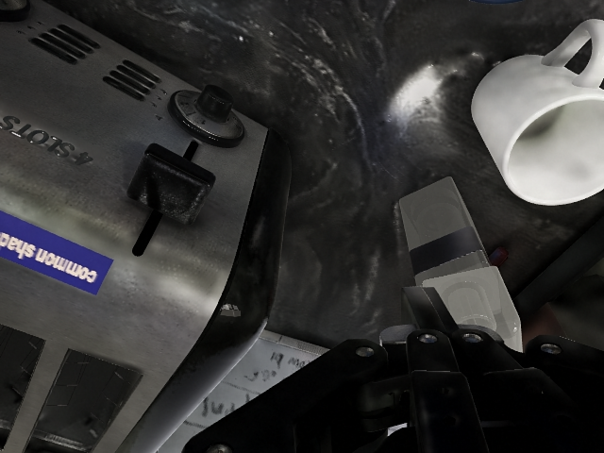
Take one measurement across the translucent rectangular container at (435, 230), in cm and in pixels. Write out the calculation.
Real span: about 4.8 cm
Opposite edges: (406, 239), (472, 220)
Apparent span = sqrt((472 - 406)^2 + (239 - 220)^2) = 69 px
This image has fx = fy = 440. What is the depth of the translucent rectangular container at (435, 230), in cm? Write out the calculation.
Distance = focal length * real span / apparent span = 440 * 4.8 / 69 = 30.6 cm
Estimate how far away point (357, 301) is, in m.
0.444
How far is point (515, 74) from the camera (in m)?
0.274
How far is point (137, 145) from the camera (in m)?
0.226
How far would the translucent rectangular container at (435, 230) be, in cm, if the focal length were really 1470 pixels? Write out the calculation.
Distance = focal length * real span / apparent span = 1470 * 4.8 / 69 = 102.3 cm
